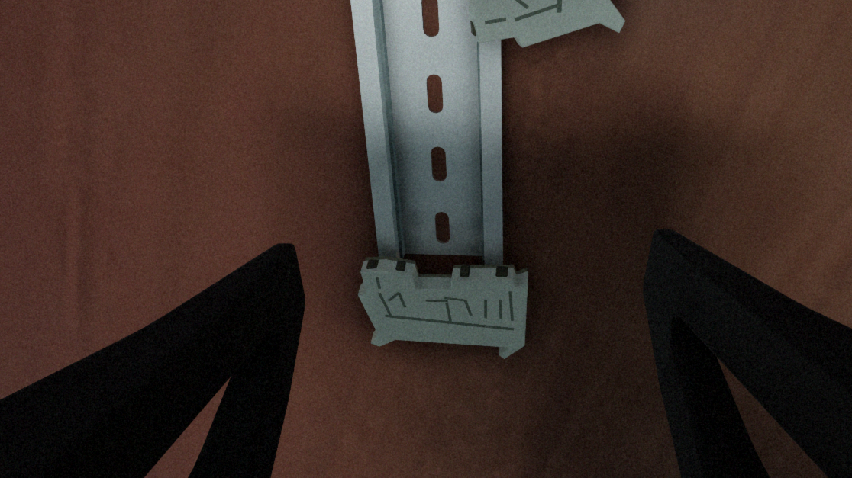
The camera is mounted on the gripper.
- lateral move to align with the grey terminal block seen at (442,306): left 0.009 m
- the spot at pixel (84,143) left or right of hand: left
- forward reach from the gripper tips to the grey terminal block seen at (442,306): 0.042 m
- the spot at pixel (84,143) distance along gripper axis: 0.070 m
